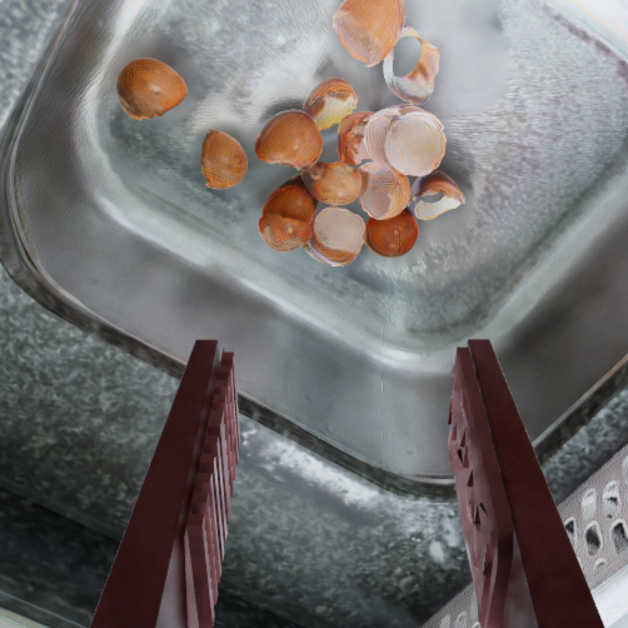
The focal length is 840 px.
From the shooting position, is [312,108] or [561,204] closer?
[312,108]

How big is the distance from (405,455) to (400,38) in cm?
29.1

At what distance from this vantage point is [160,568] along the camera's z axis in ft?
0.34

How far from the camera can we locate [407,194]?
1.919 ft

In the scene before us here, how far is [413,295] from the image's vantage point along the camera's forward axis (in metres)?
0.67

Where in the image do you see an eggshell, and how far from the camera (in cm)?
(428, 63), 56.4 cm

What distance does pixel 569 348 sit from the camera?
0.58 m

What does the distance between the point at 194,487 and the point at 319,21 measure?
0.49 m

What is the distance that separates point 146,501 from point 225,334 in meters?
0.47

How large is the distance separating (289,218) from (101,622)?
1.674 ft

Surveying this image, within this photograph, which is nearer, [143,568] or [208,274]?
[143,568]

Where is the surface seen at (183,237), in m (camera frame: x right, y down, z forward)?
(-0.096, -0.057, 0.619)

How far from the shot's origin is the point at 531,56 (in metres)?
0.56

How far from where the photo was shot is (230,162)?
0.57 metres

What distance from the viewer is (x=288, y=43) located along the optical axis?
1.850 feet

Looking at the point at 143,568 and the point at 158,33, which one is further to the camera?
the point at 158,33

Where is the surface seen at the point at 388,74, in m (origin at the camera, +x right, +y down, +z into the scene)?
(0.049, -0.159, 0.554)

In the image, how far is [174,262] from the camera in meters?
0.60
